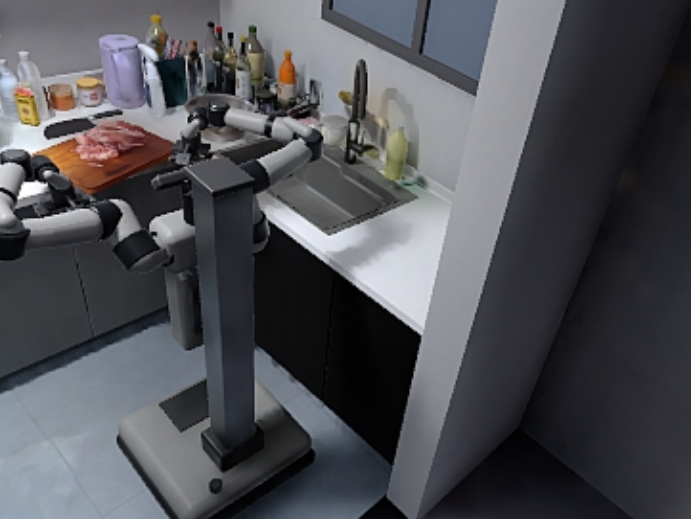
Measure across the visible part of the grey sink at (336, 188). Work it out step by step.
True size ≈ 26.9 cm
Edges: (315, 224), (351, 166)
Apparent size = √((351 - 315)² + (224 - 166)²) = 68 px
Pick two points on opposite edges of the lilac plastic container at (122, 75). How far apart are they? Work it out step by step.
True size ≈ 22.1 cm
Edges: (120, 52), (127, 109)
Apparent size = √((127 - 120)² + (109 - 52)²) = 57 px
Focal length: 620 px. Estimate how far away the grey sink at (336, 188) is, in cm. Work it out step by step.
Depth = focal length · true size / apparent size = 620 · 26.9 / 68 = 245.3 cm
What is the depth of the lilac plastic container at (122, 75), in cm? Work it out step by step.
Depth = focal length · true size / apparent size = 620 · 22.1 / 57 = 240.4 cm
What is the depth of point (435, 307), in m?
1.628
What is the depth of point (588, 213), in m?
1.787
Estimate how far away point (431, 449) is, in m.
1.892
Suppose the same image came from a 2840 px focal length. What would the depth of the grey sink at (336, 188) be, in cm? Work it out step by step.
Depth = focal length · true size / apparent size = 2840 · 26.9 / 68 = 1123.5 cm
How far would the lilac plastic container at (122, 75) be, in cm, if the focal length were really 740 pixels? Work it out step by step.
Depth = focal length · true size / apparent size = 740 · 22.1 / 57 = 286.9 cm
